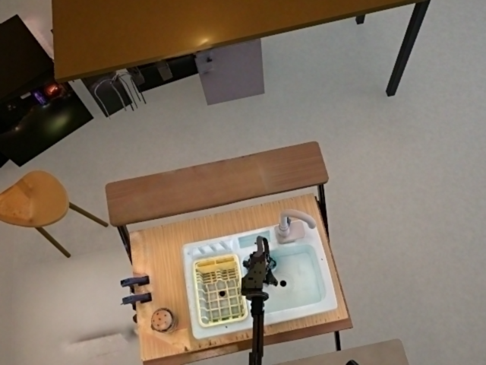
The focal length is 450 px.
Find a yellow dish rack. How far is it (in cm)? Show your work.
Pixel: (203, 263)
Opposite edges: (212, 256), (224, 323)
Span in pixels = sqrt((224 - 212)^2 + (323 - 256)^2) = 68 px
Real span ≈ 18.4 cm
Distance = focal length * real span / span in pixels = 450 * 18.4 / 68 = 121.8 cm
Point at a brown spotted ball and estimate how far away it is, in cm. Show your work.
Pixel: (163, 316)
Opposite edges: (151, 320), (171, 320)
Span in pixels = 171 - 151 = 20 px
Real span ≈ 5.3 cm
Distance = focal length * real span / span in pixels = 450 * 5.3 / 20 = 119.2 cm
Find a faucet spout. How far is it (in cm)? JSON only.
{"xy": [285, 218], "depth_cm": 115.2}
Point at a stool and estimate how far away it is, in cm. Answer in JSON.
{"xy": [31, 192], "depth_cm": 184.0}
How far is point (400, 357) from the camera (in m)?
1.215
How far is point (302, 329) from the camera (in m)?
1.260
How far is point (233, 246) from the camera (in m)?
1.276
